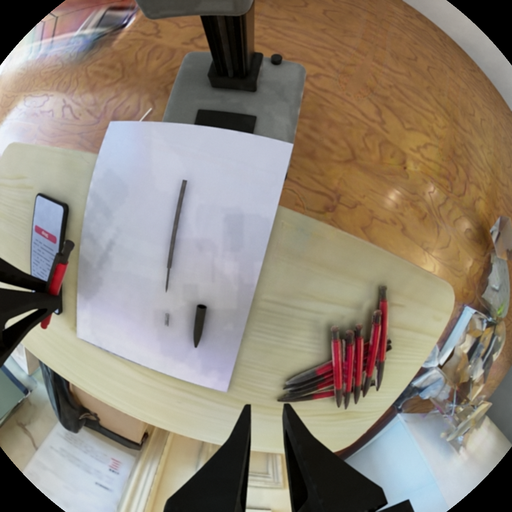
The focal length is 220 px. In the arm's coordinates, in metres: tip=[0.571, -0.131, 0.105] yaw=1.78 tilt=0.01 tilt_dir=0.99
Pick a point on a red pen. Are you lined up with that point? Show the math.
Red pen: at (54, 279)
Spot straight below the gripper: (260, 314)
Error right in the image: about -0.152 m
Error up in the image: about 0.066 m
Image right, in the arm's axes = (cos(yaw), sin(yaw)) = (cos(1.78), sin(1.78)) = (-0.208, 0.978)
Image up, in the arm's axes = (-sin(yaw), cos(yaw)) = (-0.978, -0.208)
Move = error right * image right + error up * image up = -0.152 * (-0.208, 0.978) + 0.066 * (-0.978, -0.208) = (-0.033, -0.162) m
Goal = tip + move = (0.571, -0.131) + (-0.033, -0.162) = (0.538, -0.293) m
Length of the move = sqrt((-0.033)^2 + (-0.162)^2) = 0.165 m
Lined up (within 0.02 m)? 0.165 >= 0.02, so no
